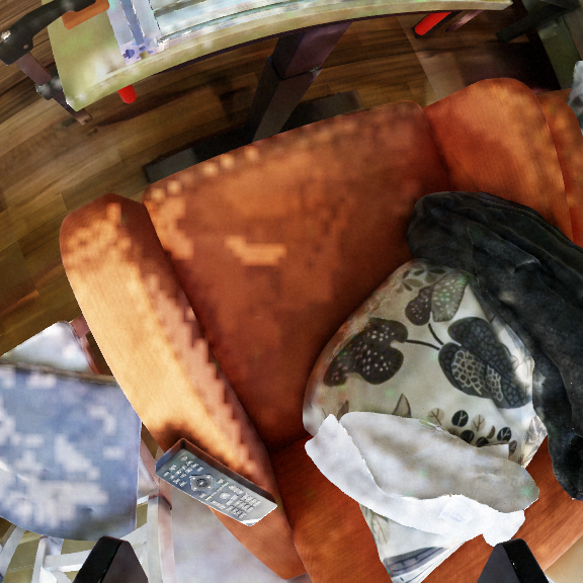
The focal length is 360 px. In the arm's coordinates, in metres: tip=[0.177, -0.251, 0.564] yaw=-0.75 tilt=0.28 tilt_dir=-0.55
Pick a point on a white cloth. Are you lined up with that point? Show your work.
White cloth: at (403, 470)
Where the gripper would land: (224, 288)
Error right in the image ≈ 0.162 m
Error up in the image ≈ -0.164 m
Image right, in the arm's axes = (cos(yaw), sin(yaw)) = (cos(-0.75), sin(-0.75)) = (0.732, -0.682)
Image up, in the arm's axes = (-sin(yaw), cos(yaw)) = (0.682, 0.732)
Move = error right × image right + error up × image up = 0.162 × (0.732, -0.682) + (-0.164) × (0.682, 0.732) = (0.007, -0.231) m
New position = tip + move = (0.177, -0.251) + (0.007, -0.231) = (0.184, -0.482) m
Length of the move = √(0.007² + (-0.231)²) = 0.231 m
Lined up (within 0.02 m)? 0.231 ≥ 0.02, so no
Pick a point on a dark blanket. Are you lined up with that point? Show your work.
Dark blanket: at (582, 435)
Where the gripper would land: (224, 288)
Error right in the image ≈ 0.306 m
Error up in the image ≈ -0.104 m
Image right, in the arm's axes = (cos(yaw), sin(yaw)) = (cos(-0.75), sin(-0.75)) = (0.732, -0.682)
Image up, in the arm's axes = (-sin(yaw), cos(yaw)) = (0.682, 0.732)
Move = error right × image right + error up × image up = 0.306 × (0.732, -0.682) + (-0.104) × (0.682, 0.732) = (0.153, -0.285) m
New position = tip + move = (0.177, -0.251) + (0.153, -0.285) = (0.330, -0.536) m
Length of the move = √(0.153² + (-0.285)²) = 0.323 m
Lined up (within 0.02 m)? 0.323 ≥ 0.02, so no
